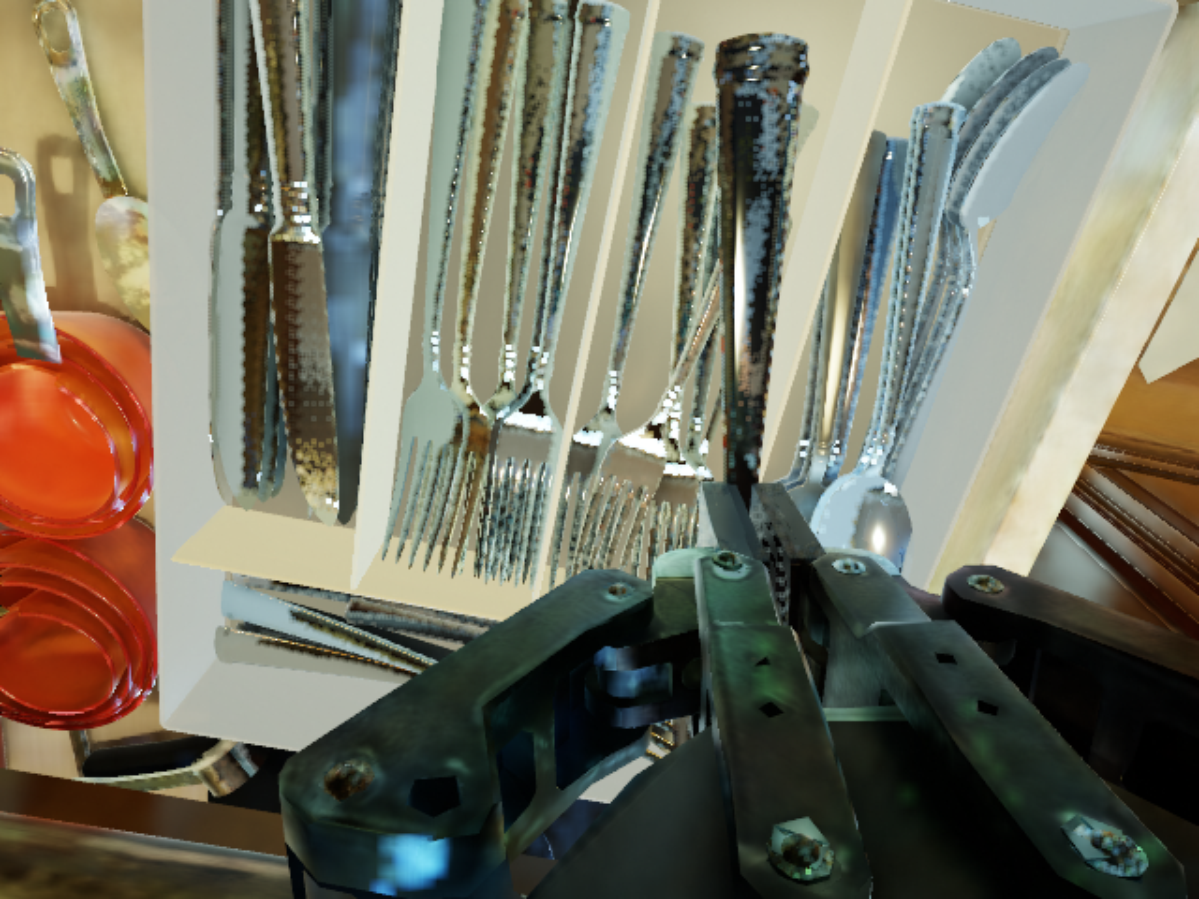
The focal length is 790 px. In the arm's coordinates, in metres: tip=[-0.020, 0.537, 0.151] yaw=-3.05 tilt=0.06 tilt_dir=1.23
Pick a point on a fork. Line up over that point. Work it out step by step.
Fork: pixel (697, 407)
Where the gripper would land: (684, 353)
Offset right in the picture ~ 0.006 m
Offset up in the picture ~ -0.023 m
Picture right, in the arm's axes = (cos(yaw), sin(yaw)) = (cos(-3.05), sin(-3.05)) = (-0.996, -0.091)
Picture up, in the arm's axes = (-sin(yaw), cos(yaw)) = (0.091, -0.996)
Move = offset right * picture right + offset up * picture up = 0.006 * (-0.996, -0.091) + (-0.023) * (0.091, -0.996) = (-0.008, 0.022) m
Goal = tip + move = (-0.020, 0.537) + (-0.008, 0.022) = (-0.028, 0.559) m
Length of the move = sqrt((-0.008)**2 + 0.022**2) = 0.023 m
Lined up to begin with (within 0.02 m)? 0.023 >= 0.02, so no
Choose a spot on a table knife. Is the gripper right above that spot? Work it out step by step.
Table knife: pixel (353, 19)
Where the gripper would land: (684, 353)
Offset right in the picture ~ -0.106 m
Offset up in the picture ~ 0.109 m
Picture right, in the arm's axes = (cos(yaw), sin(yaw)) = (cos(-3.05), sin(-3.05)) = (-0.996, -0.091)
Picture up, in the arm's axes = (-sin(yaw), cos(yaw)) = (0.091, -0.996)
Move = offset right * picture right + offset up * picture up = -0.106 * (-0.996, -0.091) + 0.109 * (0.091, -0.996) = (0.115, -0.099) m
Goal = tip + move = (-0.020, 0.537) + (0.115, -0.099) = (0.095, 0.438) m
Length of the move = sqrt(0.115**2 + (-0.099)**2) = 0.152 m
Lined up (within 0.02 m)? 0.152 >= 0.02, so no
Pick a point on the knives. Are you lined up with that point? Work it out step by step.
Knives: pixel (315, 452)
Where the gripper would land: (684, 353)
Offset right in the picture ~ -0.143 m
Offset up in the picture ~ -0.038 m
Picture right, in the arm's axes = (cos(yaw), sin(yaw)) = (cos(-3.05), sin(-3.05)) = (-0.996, -0.091)
Picture up, in the arm's axes = (-sin(yaw), cos(yaw)) = (0.091, -0.996)
Move = offset right * picture right + offset up * picture up = -0.143 * (-0.996, -0.091) + (-0.038) * (0.091, -0.996) = (0.139, 0.051) m
Goal = tip + move = (-0.020, 0.537) + (0.139, 0.051) = (0.119, 0.588) m
Length of the move = sqrt(0.139**2 + 0.051**2) = 0.148 m
Lined up (within 0.02 m)? 0.148 >= 0.02, so no
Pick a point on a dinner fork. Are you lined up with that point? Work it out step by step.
Dinner fork: pixel (495, 68)
Where the gripper would land: (684, 353)
Offset right in the picture ~ -0.065 m
Offset up in the picture ~ 0.096 m
Picture right, in the arm's axes = (cos(yaw), sin(yaw)) = (cos(-3.05), sin(-3.05)) = (-0.996, -0.091)
Picture up, in the arm's axes = (-sin(yaw), cos(yaw)) = (0.091, -0.996)
Move = offset right * picture right + offset up * picture up = -0.065 * (-0.996, -0.091) + 0.096 * (0.091, -0.996) = (0.073, -0.090) m
Goal = tip + move = (-0.020, 0.537) + (0.073, -0.090) = (0.053, 0.447) m
Length of the move = sqrt(0.073**2 + (-0.090)**2) = 0.116 m
Lined up (within 0.02 m)? 0.116 >= 0.02, so no
